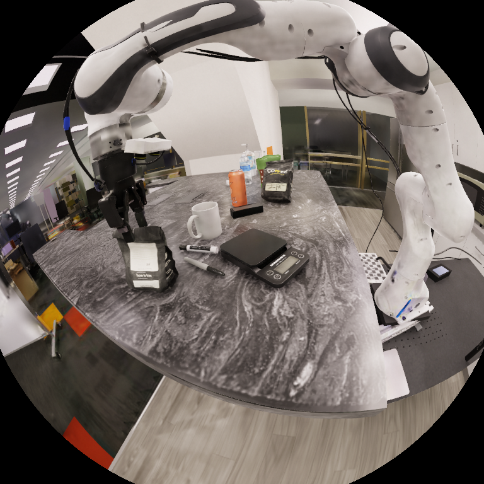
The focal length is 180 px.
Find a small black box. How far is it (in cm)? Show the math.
Position in the image: (239, 210)
Edges: (230, 213), (262, 206)
Apparent size = sqrt((262 - 230)^2 + (213 - 206)^2) = 33 px
Actual size ≈ 12.4 cm
Depth = focal length * actual size / apparent size = 180 * 12.4 / 33 = 67.6 cm
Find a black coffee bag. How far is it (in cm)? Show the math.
Position in the image: (275, 182)
Edges: (262, 179), (292, 181)
Apparent size = sqrt((292 - 262)^2 + (181 - 179)^2) = 30 px
Actual size ≈ 12.9 cm
Depth = focal length * actual size / apparent size = 180 * 12.9 / 30 = 77.4 cm
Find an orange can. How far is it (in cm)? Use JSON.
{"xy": [236, 195], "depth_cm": 72.7}
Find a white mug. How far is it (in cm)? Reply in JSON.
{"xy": [205, 214], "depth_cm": 50.7}
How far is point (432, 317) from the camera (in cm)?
36.1
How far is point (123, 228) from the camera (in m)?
0.29
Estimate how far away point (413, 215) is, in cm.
30.0
